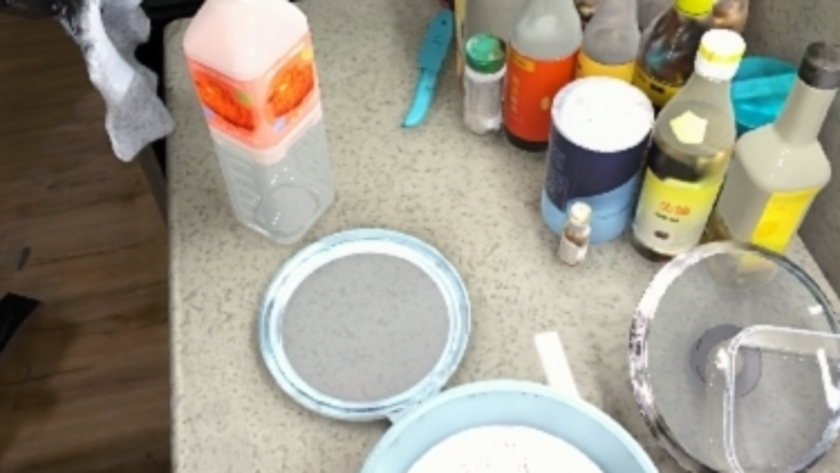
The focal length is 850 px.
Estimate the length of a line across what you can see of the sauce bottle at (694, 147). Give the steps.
Physical size ≈ 6.5 cm
Opposite edges: (652, 132), (730, 160)
Size in the image = √((730 - 652)² + (160 - 132)²) = 83 px
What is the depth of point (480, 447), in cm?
64.2
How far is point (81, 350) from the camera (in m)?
1.724
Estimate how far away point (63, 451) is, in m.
1.587
